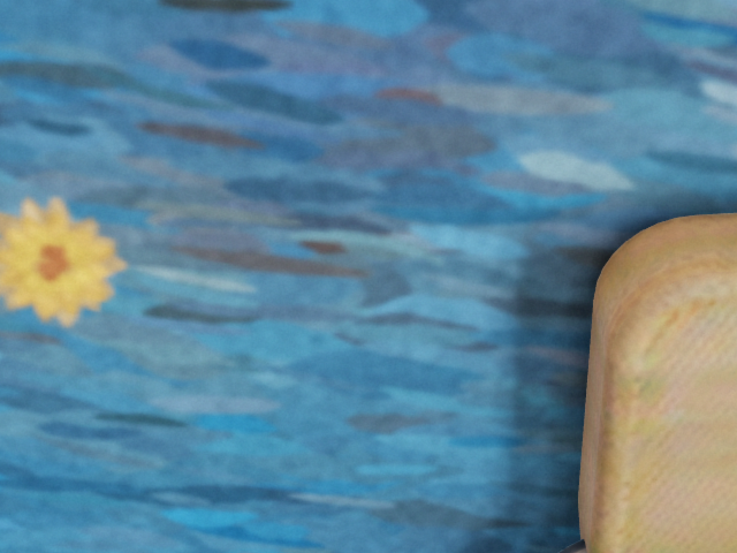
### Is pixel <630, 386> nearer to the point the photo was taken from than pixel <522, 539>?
yes

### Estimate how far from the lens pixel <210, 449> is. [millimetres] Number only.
236

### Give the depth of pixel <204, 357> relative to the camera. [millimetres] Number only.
224

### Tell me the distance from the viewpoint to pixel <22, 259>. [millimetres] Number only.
211

